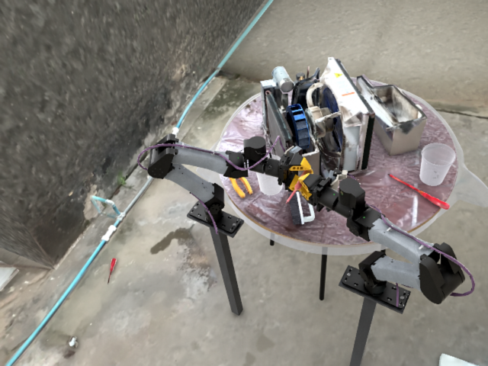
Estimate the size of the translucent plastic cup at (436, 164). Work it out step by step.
Physical span ≈ 15.9 cm
Edges: (435, 185), (439, 143)
Span in pixels = √((439 − 435)² + (185 − 143)²) = 42 px
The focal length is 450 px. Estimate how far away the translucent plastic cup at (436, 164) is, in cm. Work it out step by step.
Depth = focal length × physical span ÷ span in pixels = 450 × 15.9 ÷ 42 = 170.4 cm
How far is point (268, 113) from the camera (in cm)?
183.1
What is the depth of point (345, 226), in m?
1.62
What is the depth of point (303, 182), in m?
1.37
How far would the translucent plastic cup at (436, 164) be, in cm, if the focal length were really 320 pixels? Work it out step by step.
Depth = focal length × physical span ÷ span in pixels = 320 × 15.9 ÷ 42 = 121.1 cm
